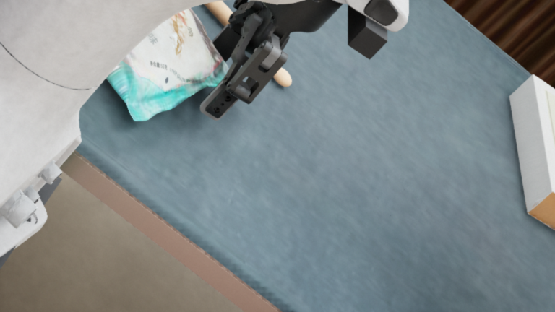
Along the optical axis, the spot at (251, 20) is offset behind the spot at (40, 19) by 1.2 ft.
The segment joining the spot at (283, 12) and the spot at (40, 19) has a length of 1.3 ft.
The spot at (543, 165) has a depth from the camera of 6.8 ft.
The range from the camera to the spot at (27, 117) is 4.5 ft.
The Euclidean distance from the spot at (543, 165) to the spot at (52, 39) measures 2.8 ft.
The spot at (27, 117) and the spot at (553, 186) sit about 2.7 ft from each other.
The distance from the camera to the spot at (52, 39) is 4.4 ft.
